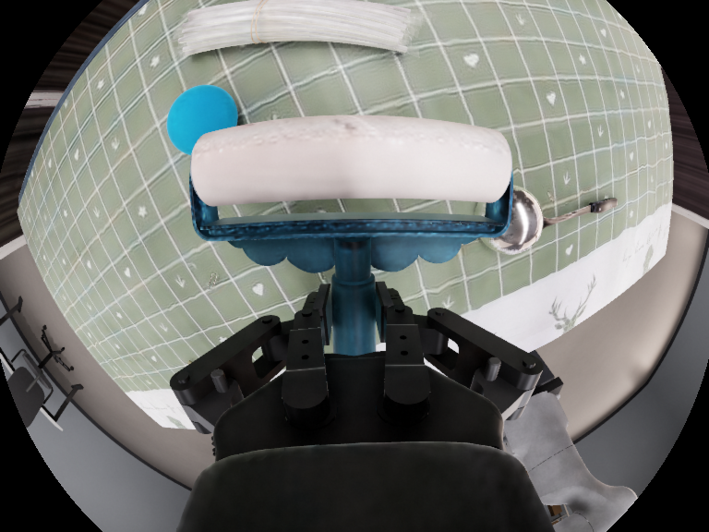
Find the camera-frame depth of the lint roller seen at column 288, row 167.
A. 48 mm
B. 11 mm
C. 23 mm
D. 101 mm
D. 101 mm

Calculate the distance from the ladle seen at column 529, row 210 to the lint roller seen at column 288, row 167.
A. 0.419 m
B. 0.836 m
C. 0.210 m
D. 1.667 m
C. 0.210 m

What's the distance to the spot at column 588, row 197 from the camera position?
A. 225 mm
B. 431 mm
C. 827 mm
A. 225 mm

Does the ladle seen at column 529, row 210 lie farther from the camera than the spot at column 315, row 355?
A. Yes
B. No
A. Yes

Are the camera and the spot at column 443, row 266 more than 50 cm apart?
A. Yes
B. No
B. No

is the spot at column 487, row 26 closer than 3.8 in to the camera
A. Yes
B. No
B. No

